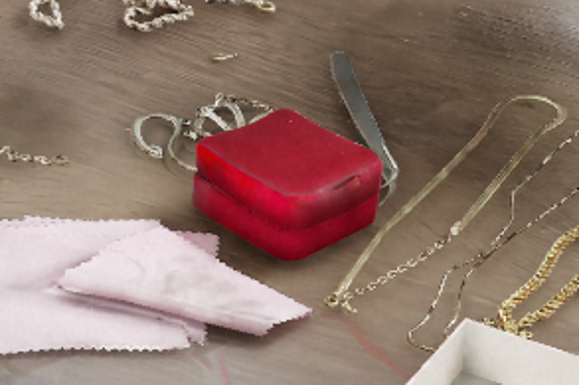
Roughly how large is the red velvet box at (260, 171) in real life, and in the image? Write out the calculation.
Actual size ≈ 7.3 cm
Opposite edges: (199, 140), (367, 226)
Size in pixels = √((367 − 199)² + (226 − 140)²) = 189 px
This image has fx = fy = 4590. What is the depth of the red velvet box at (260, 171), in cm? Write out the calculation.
Distance from the camera = focal length × actual size / size in pixels = 4590 × 7.3 / 189 = 177.3 cm
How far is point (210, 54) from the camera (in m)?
1.894
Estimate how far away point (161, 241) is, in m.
1.759
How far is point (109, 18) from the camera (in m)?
1.923
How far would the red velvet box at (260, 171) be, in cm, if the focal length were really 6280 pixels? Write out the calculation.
Distance from the camera = focal length × actual size / size in pixels = 6280 × 7.3 / 189 = 242.6 cm
